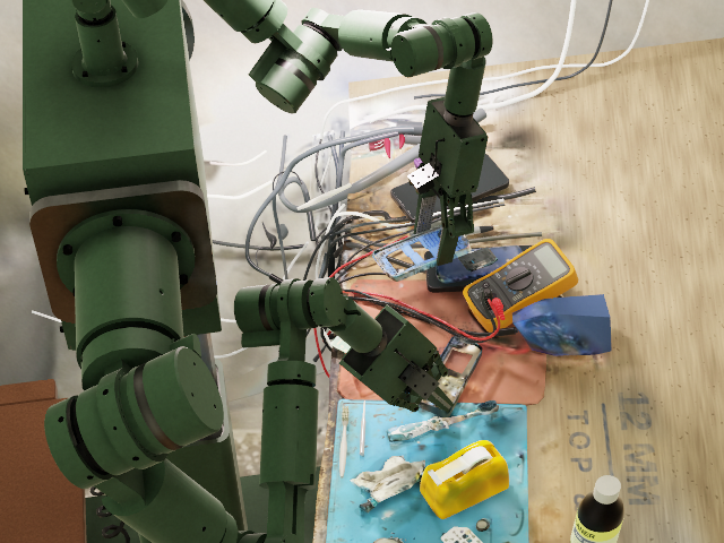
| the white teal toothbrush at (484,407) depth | 2.23 metres |
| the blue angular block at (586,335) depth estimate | 2.29 metres |
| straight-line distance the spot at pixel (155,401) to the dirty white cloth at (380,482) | 0.62 metres |
